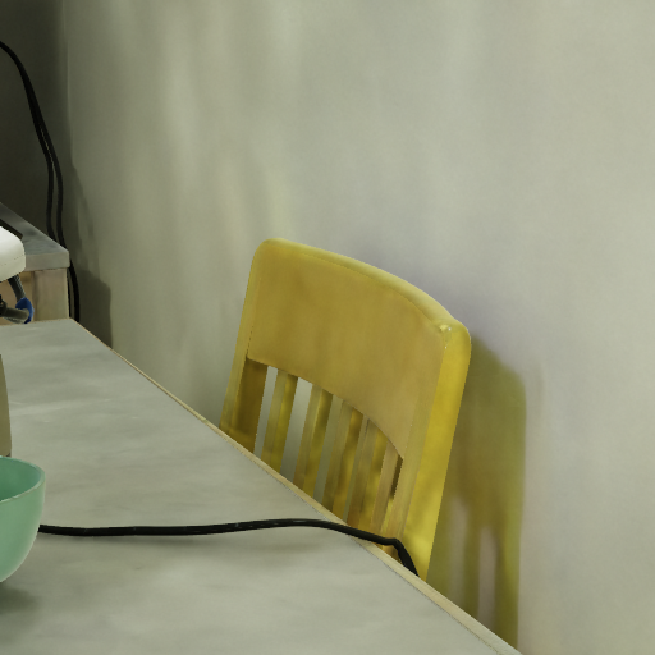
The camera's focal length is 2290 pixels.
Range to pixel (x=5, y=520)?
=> 140 centimetres.
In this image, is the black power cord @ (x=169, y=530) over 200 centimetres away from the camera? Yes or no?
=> No.
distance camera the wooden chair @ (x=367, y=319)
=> 174 centimetres.
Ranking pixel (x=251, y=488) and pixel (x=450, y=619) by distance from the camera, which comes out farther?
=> Pixel (x=251, y=488).
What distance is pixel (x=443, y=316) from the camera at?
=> 159 centimetres.
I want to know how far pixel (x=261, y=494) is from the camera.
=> 167 centimetres.
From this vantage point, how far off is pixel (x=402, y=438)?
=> 160 centimetres.
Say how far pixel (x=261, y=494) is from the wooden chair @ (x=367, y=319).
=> 16 centimetres.
